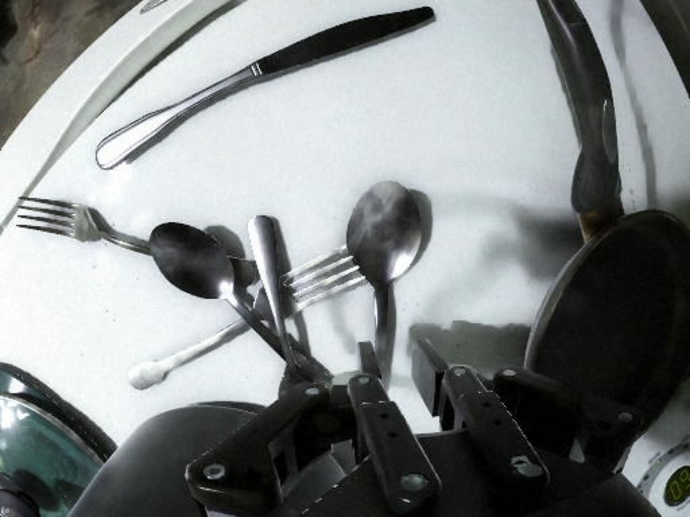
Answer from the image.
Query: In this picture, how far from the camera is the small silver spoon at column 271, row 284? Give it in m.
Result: Approx. 0.191 metres
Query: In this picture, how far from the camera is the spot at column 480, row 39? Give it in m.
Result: Approx. 0.185 metres
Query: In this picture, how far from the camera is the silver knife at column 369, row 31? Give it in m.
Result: Approx. 0.176 metres
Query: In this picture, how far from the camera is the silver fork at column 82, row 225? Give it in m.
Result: Approx. 0.182 metres
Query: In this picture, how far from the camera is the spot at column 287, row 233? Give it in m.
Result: Approx. 0.199 metres
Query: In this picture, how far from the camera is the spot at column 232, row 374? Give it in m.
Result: Approx. 0.210 metres
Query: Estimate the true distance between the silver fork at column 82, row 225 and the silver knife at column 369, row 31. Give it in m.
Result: Approx. 0.213 metres
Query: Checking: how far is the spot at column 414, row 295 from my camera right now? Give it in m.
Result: Approx. 0.209 metres
